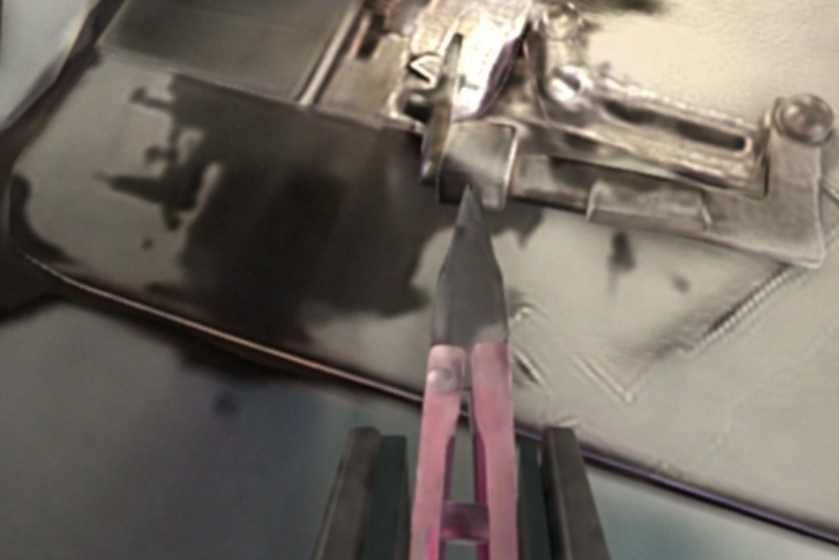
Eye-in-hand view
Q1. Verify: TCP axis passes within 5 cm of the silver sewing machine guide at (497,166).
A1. Yep.

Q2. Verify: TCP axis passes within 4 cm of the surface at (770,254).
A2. Nope.

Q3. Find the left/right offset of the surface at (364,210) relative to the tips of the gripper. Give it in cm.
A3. 2.1 cm to the left.

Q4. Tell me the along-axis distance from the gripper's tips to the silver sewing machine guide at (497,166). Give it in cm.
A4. Around 6.5 cm.

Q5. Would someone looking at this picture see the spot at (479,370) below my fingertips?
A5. Nope.

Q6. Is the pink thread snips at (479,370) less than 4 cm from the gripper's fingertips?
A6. Yep.

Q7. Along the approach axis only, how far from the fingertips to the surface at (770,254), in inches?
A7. Around 2.2 in.

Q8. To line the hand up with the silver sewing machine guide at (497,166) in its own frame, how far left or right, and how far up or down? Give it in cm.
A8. 0.7 cm to the right, 1.9 cm up.

